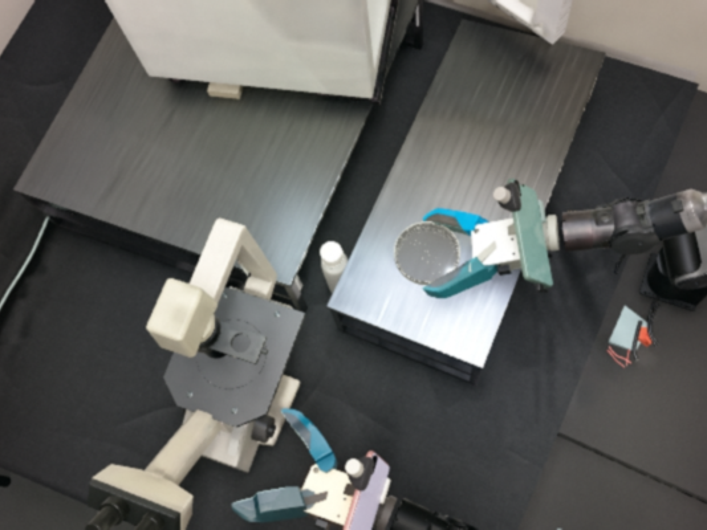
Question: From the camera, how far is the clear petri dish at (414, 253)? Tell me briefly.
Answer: Estimated at 1.24 meters.

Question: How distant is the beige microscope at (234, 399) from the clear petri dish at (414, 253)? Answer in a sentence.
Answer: My estimate is 0.35 meters.

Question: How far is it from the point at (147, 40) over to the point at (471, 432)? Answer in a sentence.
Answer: They're about 0.83 meters apart.

